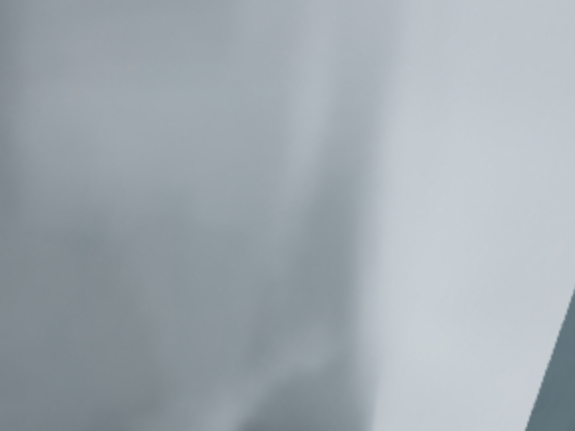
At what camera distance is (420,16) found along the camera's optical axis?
0.152 m

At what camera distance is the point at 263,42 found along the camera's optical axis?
12.6 centimetres

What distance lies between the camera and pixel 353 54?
0.142m

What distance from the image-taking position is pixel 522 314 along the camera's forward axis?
245mm

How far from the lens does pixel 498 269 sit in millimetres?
218

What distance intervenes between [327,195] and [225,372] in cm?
5.3

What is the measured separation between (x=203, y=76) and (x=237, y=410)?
0.278 feet

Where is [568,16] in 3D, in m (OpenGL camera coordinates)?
(0.097, 0.067, -0.196)

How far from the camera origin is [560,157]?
0.223m

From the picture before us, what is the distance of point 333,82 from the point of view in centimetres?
14.0

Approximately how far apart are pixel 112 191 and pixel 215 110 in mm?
27

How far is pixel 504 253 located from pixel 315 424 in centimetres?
10.4

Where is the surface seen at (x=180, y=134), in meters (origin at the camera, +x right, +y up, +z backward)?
(-0.020, 0.015, -0.119)

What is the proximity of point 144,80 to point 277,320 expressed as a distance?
0.068 m

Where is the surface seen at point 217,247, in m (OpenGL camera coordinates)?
(-0.015, -0.008, -0.132)

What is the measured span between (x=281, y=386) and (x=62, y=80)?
0.095 metres

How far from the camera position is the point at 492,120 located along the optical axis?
0.185 m

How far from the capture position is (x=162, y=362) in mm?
130
